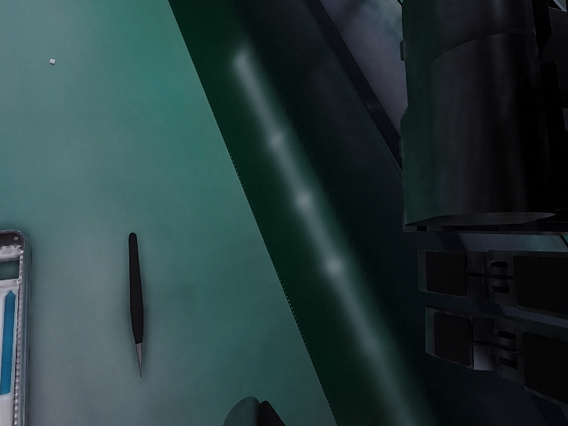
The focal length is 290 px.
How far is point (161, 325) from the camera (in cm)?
25.0
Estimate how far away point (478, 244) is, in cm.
48.3
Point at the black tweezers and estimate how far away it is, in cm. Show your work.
Position in the image: (138, 311)
Edges: (134, 233), (138, 361)
Size in pixels = √((138 - 134)² + (361 - 233)²) = 128 px
Actual size ≈ 10.8 cm
Distance from the camera = focal length × actual size / size in pixels = 290 × 10.8 / 128 = 24.5 cm
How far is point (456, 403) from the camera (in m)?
0.340
